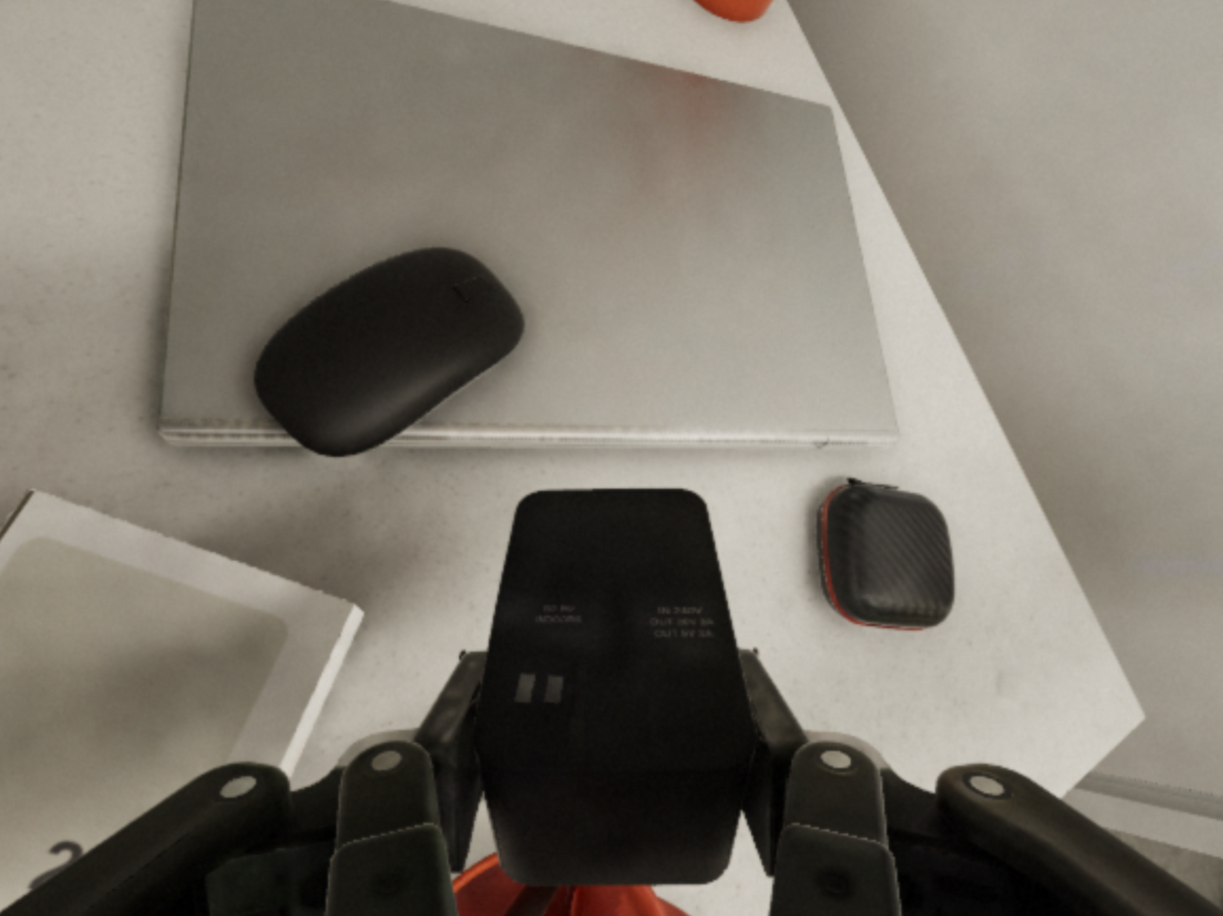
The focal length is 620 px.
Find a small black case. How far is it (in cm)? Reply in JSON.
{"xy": [893, 582], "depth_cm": 31.1}
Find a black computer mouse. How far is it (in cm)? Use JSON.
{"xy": [377, 358], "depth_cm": 23.3}
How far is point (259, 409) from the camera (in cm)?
24.4
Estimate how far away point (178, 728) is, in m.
0.155
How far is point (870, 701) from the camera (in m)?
0.327
